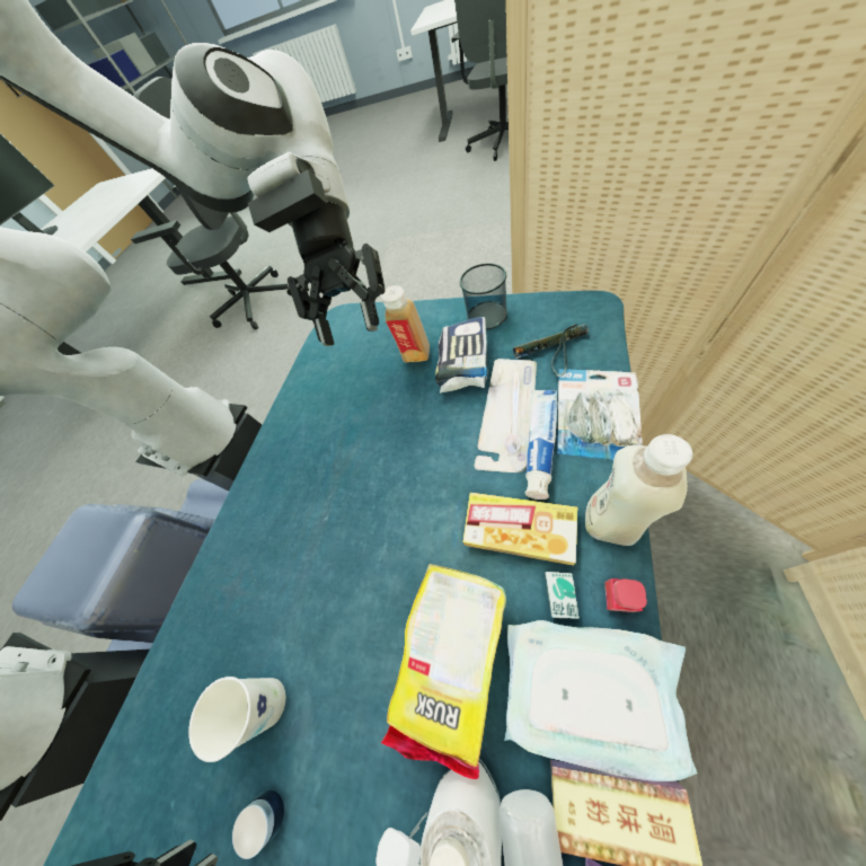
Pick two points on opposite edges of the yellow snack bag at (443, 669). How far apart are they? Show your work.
Actual size ≈ 9.8 cm
Edges: (402, 661), (490, 679)
Apparent size = √((490 − 402)² + (679 − 661)²) = 90 px
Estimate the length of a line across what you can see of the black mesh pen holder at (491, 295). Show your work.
Actual size ≈ 8.0 cm
Edges: (464, 301), (506, 292)
Apparent size = √((506 − 464)² + (301 − 292)²) = 43 px
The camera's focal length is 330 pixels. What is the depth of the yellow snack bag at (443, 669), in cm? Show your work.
Distance = focal length × actual size ÷ apparent size = 330 × 9.8 ÷ 90 = 35.9 cm
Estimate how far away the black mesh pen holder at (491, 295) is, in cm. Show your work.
Distance = focal length × actual size ÷ apparent size = 330 × 8.0 ÷ 43 = 61.4 cm
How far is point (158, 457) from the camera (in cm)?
70.6
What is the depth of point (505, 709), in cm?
38.1
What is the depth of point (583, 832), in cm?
30.8
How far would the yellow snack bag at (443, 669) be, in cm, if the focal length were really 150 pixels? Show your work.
Distance = focal length × actual size ÷ apparent size = 150 × 9.8 ÷ 90 = 16.3 cm
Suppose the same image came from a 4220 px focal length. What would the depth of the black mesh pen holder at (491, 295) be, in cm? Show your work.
Distance = focal length × actual size ÷ apparent size = 4220 × 8.0 ÷ 43 = 785.1 cm
